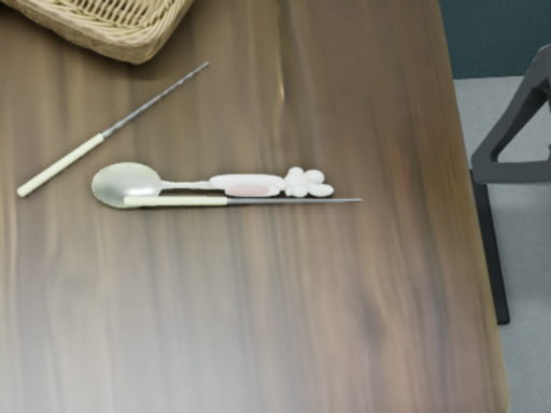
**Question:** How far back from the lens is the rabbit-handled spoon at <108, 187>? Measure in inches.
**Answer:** Maybe 42.1 inches.

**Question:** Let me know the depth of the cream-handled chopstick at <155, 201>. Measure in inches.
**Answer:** I'd estimate 42.0 inches.

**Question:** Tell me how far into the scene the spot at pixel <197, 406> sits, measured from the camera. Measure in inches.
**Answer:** 40.4 inches, roughly.

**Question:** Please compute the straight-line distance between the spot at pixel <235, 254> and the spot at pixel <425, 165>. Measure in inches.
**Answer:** My estimate is 6.8 inches.

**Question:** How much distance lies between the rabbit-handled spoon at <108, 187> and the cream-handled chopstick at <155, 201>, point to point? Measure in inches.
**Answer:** roughly 1.5 inches

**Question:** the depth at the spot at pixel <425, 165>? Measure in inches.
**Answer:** About 43.9 inches from the camera.

